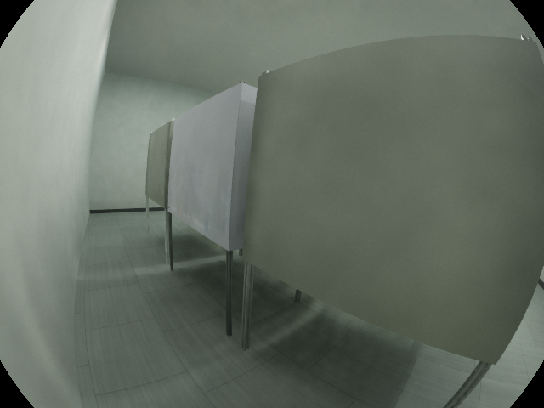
Operator: how far away is the spot at pixel (263, 351) from the camera in this shot
Roughly is fine.
Robot: 4 feet
Operator: How much distance separates the camera from the spot at pixel (371, 290)? Roughly is fine.
Robot: 2 feet
Operator: camera to the spot at pixel (253, 330) distance pls
Roughly is fine.
Robot: 5 feet
Operator: Which is further off, the spot at pixel (184, 240) or the spot at pixel (228, 189)?
Robot: the spot at pixel (184, 240)
